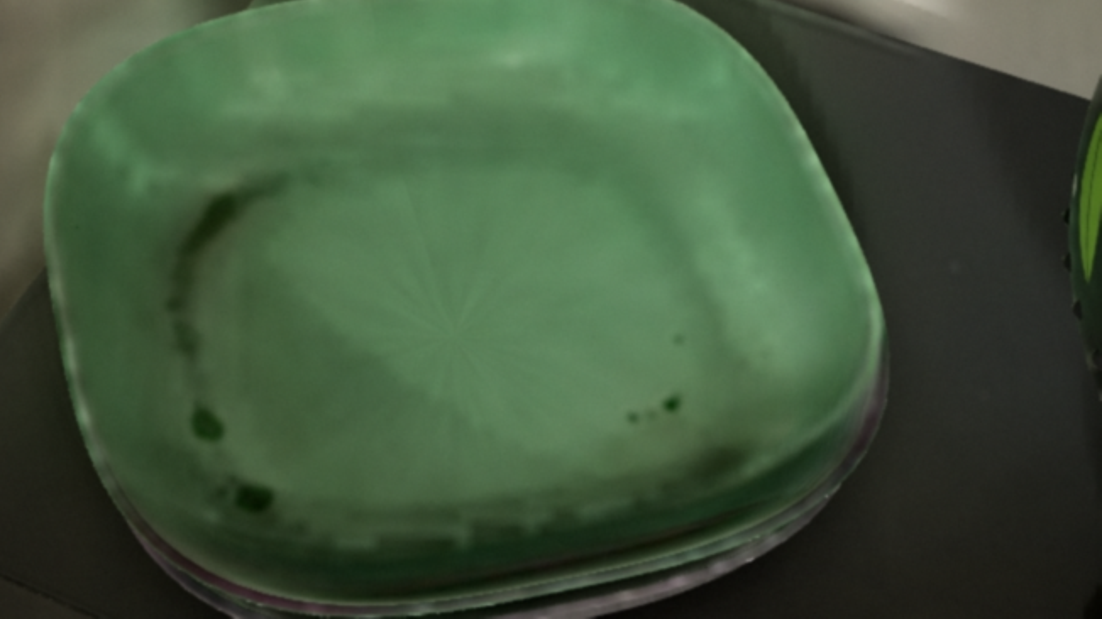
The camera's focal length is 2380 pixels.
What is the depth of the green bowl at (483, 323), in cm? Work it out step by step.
Real size ≈ 13.5 cm
Edges: (64, 368), (844, 212)
Size in pixels = √((844 - 64)² + (368 - 212)²) = 795 px
Depth = focal length · real size / size in pixels = 2380 · 13.5 / 795 = 40.4 cm
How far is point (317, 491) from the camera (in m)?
0.391
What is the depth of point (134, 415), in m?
0.389
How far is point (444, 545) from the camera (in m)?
0.384
